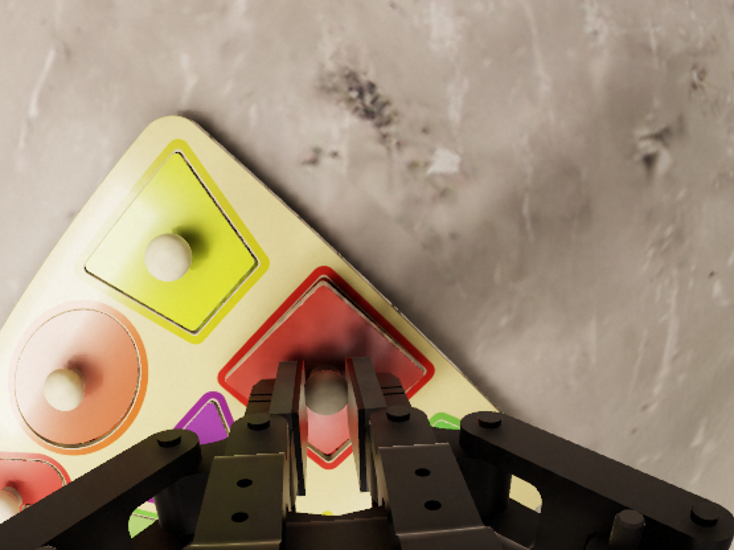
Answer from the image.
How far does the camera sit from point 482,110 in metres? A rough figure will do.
Point 482,110 sits about 0.16 meters away.

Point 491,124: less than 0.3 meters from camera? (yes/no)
yes

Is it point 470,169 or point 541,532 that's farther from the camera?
It would be point 470,169.

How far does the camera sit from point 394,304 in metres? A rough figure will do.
The camera is 0.17 meters from point 394,304.

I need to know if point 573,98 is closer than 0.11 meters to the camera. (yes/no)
no

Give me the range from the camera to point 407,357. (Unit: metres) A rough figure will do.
0.16 meters from the camera.

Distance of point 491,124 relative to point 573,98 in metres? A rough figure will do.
Approximately 0.03 meters.

